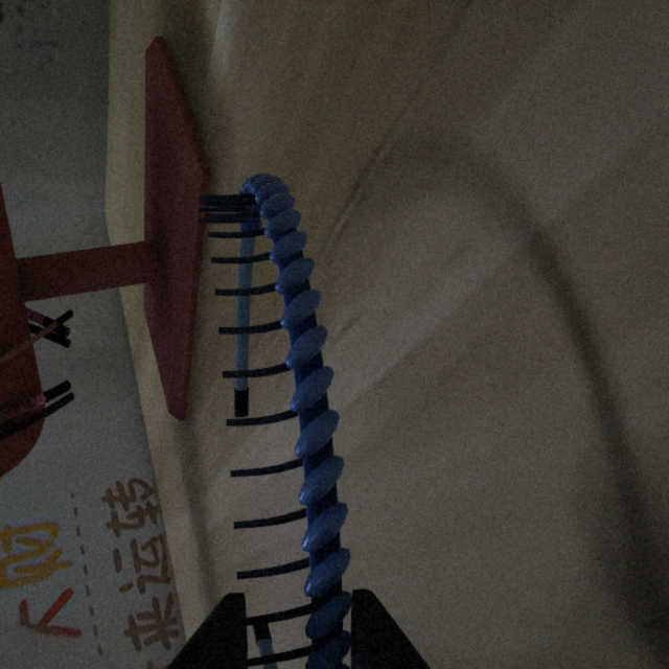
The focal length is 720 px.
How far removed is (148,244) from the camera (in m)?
0.448

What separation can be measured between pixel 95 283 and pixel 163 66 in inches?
5.32

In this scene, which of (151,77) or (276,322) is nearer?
(276,322)

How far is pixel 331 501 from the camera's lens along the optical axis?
109mm

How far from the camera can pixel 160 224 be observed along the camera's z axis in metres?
0.435

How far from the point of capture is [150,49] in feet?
1.288

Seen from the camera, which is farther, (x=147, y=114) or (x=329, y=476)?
(x=147, y=114)

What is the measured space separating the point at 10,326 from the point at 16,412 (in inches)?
2.52

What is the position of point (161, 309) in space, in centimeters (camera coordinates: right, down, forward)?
(-11.6, -1.7, 48.3)

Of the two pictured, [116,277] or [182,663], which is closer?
[182,663]

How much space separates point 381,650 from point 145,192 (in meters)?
0.425

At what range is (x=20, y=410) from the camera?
443mm

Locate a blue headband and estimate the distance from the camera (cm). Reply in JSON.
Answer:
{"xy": [326, 554], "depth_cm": 10.9}

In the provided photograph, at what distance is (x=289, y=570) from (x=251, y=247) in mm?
108

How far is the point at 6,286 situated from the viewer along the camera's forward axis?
0.387 m

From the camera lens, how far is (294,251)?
0.124m

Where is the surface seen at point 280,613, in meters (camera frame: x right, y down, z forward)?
(-0.008, 0.043, 0.111)

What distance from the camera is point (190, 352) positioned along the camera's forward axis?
1.507 feet
